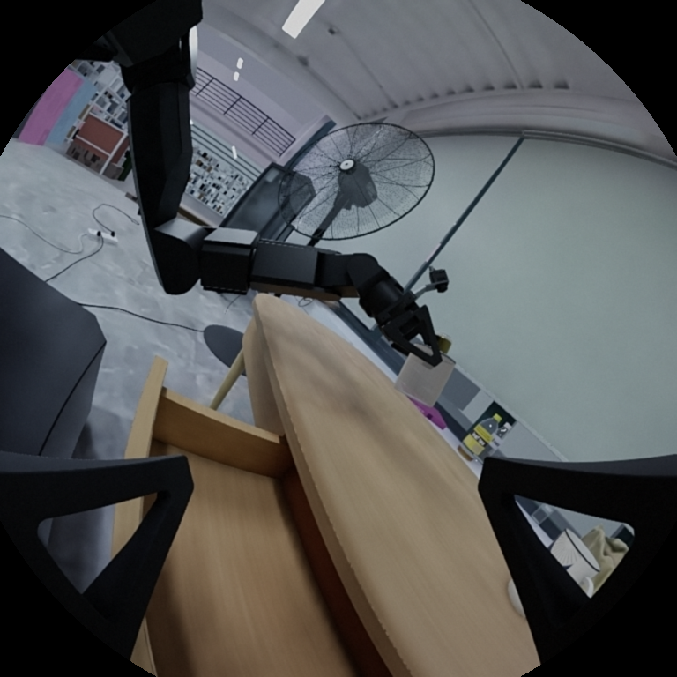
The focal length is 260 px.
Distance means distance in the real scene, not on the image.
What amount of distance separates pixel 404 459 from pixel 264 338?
280 mm

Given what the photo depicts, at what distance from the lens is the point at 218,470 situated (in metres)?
0.25

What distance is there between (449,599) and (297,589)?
14.1 cm

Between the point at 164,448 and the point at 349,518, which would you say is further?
the point at 164,448

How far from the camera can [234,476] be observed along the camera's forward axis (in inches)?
10.33

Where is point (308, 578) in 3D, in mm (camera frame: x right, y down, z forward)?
(-31, 246, 191)

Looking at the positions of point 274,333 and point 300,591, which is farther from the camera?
point 274,333

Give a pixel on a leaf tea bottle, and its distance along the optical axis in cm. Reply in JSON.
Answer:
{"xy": [487, 425], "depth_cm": 82.9}

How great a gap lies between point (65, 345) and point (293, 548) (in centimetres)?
47.0

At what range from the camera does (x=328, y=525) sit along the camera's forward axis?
6.31 inches

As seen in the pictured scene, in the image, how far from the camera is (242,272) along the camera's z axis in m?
0.37

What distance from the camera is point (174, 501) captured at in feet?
0.20

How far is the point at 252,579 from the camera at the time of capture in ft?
0.52

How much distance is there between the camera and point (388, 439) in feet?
1.24

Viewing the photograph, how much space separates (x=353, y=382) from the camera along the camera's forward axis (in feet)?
1.73

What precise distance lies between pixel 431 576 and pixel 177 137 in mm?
578

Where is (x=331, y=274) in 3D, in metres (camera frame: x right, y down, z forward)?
(-0.012, -0.100, 0.406)

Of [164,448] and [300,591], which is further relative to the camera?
[164,448]
